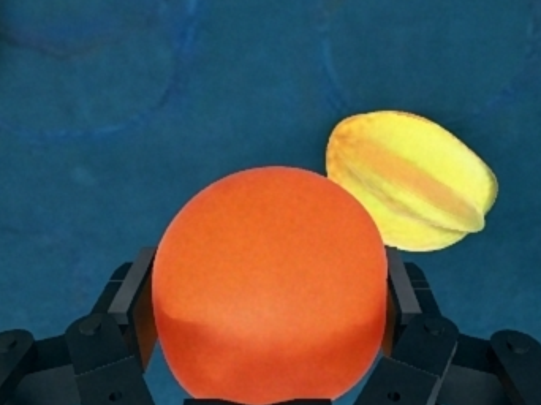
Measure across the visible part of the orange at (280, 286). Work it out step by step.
True span ~ 6.4 cm
Edge pixels: (151, 286), (385, 286)
Span in pixels = 385 - 151 = 234 px
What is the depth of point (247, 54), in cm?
25.5
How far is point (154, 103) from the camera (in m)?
0.27
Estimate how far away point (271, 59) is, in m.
0.26
